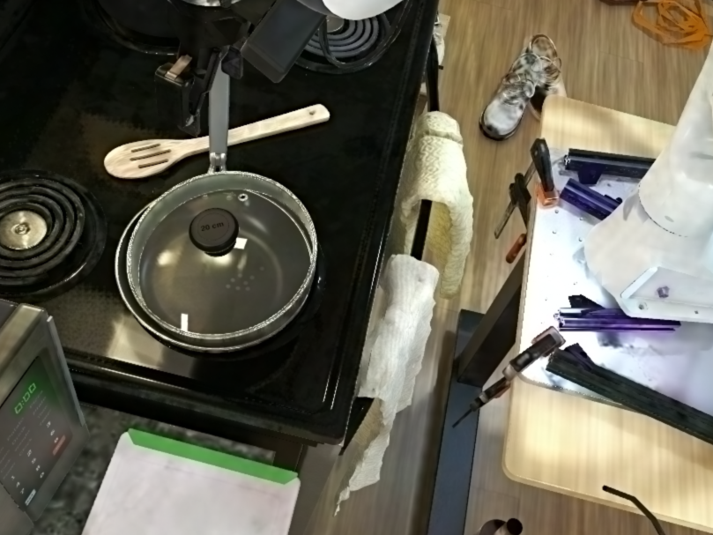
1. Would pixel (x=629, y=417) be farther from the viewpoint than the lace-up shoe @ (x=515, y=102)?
No
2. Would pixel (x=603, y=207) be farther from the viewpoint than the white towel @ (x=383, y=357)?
Yes
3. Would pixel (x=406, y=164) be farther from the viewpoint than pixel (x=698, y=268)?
Yes
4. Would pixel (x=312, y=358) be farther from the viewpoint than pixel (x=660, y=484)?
No
